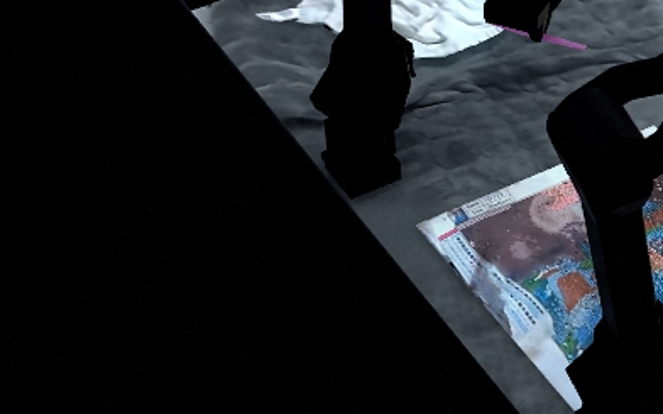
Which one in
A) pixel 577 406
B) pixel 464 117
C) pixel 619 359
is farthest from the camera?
pixel 464 117

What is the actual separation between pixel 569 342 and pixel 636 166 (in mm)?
434

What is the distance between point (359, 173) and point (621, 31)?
1.351ft

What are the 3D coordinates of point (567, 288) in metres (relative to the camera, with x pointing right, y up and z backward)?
(0.232, -0.080, -1.549)

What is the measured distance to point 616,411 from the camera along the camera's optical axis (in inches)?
52.10

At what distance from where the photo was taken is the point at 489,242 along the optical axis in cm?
160.4

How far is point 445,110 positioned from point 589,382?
0.513m

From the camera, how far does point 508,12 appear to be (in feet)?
5.403

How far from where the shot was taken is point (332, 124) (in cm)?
164.0

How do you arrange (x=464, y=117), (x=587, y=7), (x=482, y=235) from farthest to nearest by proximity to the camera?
1. (x=587, y=7)
2. (x=464, y=117)
3. (x=482, y=235)

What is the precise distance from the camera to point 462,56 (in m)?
1.850

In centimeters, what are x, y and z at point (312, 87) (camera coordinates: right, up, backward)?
(-2.2, 13.8, -181.6)

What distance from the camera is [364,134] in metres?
1.599

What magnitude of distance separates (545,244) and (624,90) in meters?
0.463

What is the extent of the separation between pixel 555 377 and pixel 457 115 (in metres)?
0.398

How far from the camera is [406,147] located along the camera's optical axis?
1723mm

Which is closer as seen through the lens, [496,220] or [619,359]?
[619,359]

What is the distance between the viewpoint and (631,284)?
1.205 metres

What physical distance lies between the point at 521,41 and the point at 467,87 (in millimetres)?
112

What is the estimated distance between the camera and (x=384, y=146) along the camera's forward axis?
5.443 feet

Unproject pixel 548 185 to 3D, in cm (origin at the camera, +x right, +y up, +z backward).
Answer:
(22.9, 2.3, -166.1)

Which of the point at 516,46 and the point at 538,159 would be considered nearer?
the point at 538,159
